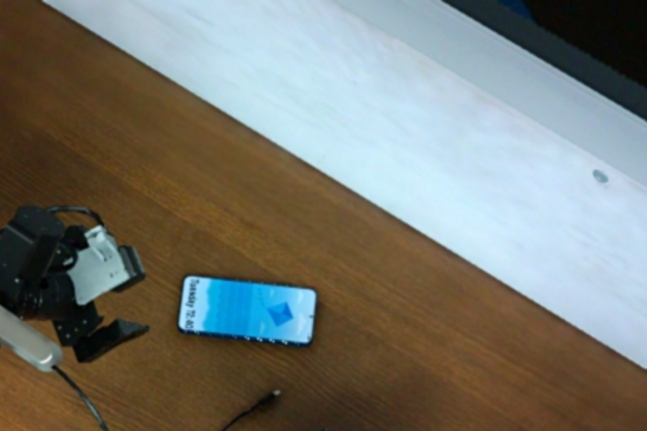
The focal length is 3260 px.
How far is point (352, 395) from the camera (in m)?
3.715
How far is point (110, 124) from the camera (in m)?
3.877
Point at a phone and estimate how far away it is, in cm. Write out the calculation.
Location: (212, 313)
Endpoints: (179, 303), (315, 318)
Apparent size = √((315 − 179)² + (318 − 303)²) = 137 px
True size ≈ 15.8 cm
Distance = focal length × true size ÷ apparent size = 3260 × 15.8 ÷ 137 = 376.0 cm
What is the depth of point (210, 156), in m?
3.860
